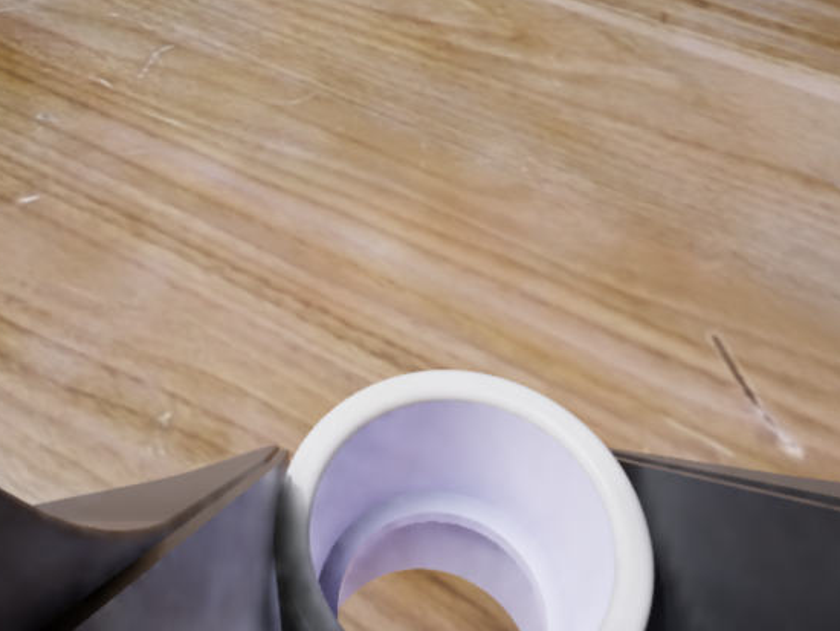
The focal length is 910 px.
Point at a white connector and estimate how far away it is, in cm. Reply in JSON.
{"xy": [573, 573], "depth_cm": 9.3}
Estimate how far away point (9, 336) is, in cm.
26.8
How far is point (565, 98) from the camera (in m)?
0.31
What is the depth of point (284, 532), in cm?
8.0
